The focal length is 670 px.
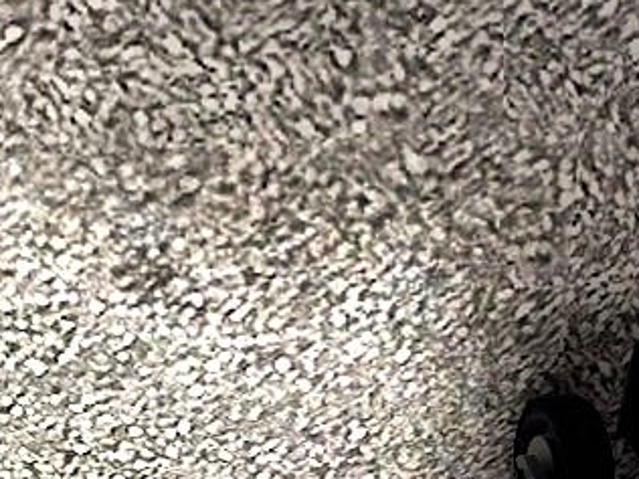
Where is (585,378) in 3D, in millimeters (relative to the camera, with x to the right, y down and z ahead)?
(271, 141, 635)

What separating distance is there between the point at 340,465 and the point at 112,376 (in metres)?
0.244

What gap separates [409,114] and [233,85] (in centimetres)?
14.4

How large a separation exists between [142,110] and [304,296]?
212 millimetres

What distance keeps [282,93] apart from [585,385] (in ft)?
1.366

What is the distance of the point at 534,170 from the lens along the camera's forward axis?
0.560m

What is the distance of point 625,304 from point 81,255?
0.514 m

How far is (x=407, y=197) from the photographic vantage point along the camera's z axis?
1.842 ft

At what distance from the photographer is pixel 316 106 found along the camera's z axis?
532 millimetres

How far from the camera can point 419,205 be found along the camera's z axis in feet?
1.852

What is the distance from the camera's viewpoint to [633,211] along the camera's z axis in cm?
57.8

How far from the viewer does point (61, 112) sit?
51.9 cm

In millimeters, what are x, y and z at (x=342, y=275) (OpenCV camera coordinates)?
(20, 32, 581)

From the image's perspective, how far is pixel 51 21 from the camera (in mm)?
494

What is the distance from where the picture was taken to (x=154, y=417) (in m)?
0.619

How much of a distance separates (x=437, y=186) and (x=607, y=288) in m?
0.203

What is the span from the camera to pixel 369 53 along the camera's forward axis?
20.48 inches

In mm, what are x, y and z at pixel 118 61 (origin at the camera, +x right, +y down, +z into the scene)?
(-161, -144, 509)
